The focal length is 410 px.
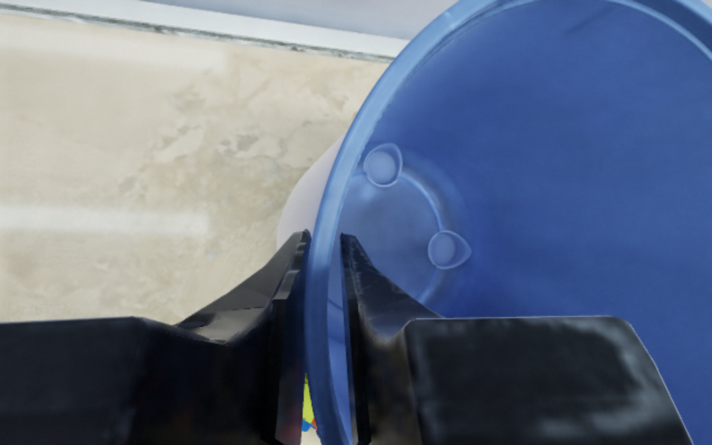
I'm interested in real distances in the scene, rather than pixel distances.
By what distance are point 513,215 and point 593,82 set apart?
0.16m

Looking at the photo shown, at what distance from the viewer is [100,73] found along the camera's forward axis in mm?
365

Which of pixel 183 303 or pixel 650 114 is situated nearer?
pixel 650 114

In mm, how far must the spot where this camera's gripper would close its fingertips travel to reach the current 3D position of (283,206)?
269

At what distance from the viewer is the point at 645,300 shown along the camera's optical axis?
256mm

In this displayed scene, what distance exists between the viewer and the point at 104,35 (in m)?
0.37

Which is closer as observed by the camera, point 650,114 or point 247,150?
point 650,114

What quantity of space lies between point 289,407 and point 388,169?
342mm

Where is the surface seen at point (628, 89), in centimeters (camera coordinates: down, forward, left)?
(-7.0, 21.3, -14.3)

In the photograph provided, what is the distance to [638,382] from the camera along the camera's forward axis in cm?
3.3

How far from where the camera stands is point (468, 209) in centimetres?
41.4

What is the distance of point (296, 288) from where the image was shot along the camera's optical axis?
103 mm

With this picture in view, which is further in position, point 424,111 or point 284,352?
point 424,111

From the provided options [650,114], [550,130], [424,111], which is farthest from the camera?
[424,111]

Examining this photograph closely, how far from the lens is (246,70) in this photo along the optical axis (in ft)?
1.30

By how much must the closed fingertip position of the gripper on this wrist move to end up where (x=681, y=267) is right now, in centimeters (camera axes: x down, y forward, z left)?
(2.3, 9.5, -20.5)

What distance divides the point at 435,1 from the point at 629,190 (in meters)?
0.25

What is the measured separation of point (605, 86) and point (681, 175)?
6.8 centimetres

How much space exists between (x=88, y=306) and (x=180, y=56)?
0.24 metres

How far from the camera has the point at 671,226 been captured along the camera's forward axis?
0.794 feet

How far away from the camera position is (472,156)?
14.02 inches

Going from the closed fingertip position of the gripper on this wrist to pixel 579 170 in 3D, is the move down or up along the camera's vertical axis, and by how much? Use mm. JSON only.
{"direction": "up", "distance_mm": 39}

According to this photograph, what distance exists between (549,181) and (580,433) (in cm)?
31.2

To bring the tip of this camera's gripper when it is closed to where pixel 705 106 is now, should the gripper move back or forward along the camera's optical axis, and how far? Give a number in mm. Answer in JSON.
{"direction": "forward", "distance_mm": 52}

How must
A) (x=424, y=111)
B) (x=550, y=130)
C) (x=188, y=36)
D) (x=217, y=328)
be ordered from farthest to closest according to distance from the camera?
(x=188, y=36) → (x=424, y=111) → (x=550, y=130) → (x=217, y=328)

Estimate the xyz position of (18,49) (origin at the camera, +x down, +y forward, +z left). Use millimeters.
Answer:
(-149, 350, 291)

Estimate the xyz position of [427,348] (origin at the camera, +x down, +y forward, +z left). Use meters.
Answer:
(0.010, 0.033, -0.006)
